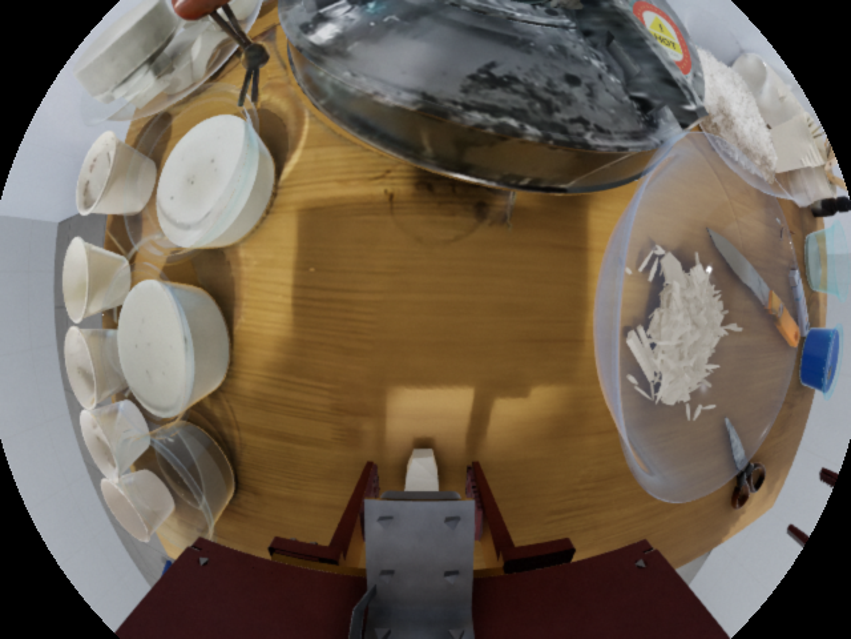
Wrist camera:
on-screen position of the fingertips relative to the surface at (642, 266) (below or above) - below
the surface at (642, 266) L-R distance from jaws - 140 mm right
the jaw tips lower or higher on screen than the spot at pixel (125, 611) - higher
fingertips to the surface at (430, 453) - 4 mm right, then 11 mm up, then 11 mm forward
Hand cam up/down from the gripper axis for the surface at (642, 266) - up
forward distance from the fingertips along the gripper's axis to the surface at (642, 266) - 13 mm
